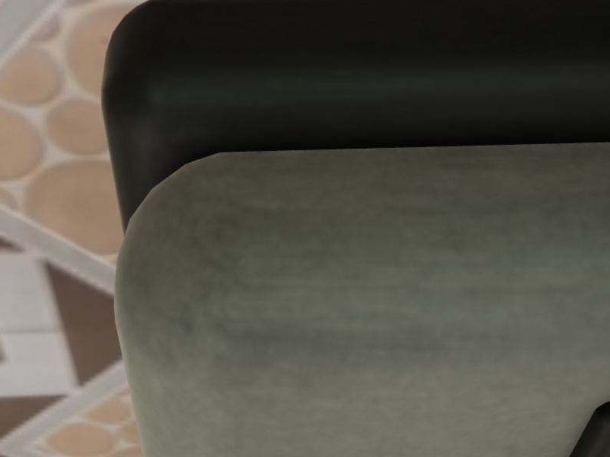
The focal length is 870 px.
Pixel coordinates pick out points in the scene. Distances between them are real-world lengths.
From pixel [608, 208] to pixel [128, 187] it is 156 mm.
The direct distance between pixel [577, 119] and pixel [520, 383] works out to 94 mm.
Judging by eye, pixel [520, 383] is 241 mm from the camera.
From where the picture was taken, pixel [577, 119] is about 285 mm away.
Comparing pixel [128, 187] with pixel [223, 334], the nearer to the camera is pixel [223, 334].
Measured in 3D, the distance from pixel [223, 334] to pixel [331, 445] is 54 mm.
